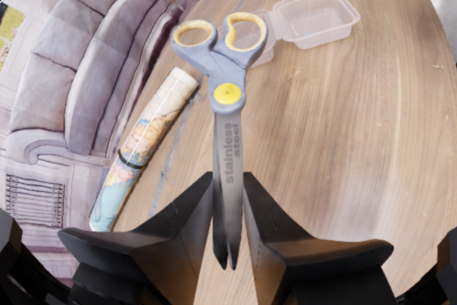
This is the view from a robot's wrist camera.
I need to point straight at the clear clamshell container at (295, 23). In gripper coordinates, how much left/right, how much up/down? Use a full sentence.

It's 11.2 centimeters right and 13.6 centimeters up in the gripper's frame.

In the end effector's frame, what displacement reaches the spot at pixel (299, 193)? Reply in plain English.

7.8 centimeters right, 8.7 centimeters down and 8.7 centimeters forward in the hand's frame.

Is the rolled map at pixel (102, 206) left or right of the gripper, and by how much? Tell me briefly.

31.6 centimeters left, more or less.

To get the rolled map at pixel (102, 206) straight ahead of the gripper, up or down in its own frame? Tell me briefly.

Move down.

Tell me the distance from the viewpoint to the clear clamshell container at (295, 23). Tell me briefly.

The clear clamshell container at (295, 23) sits about 31.5 centimeters away.

